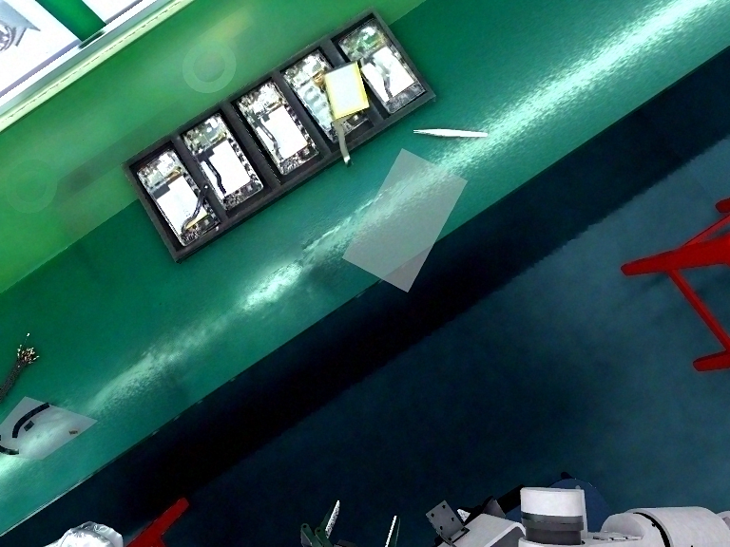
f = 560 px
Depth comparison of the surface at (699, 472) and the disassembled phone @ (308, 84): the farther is the surface at (699, 472).
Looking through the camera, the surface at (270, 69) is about 0.94 m away.
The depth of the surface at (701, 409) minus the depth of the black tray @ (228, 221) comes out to 0.59 m.
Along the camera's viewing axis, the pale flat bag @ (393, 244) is 0.90 m out.
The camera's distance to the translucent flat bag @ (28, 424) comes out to 0.92 m.
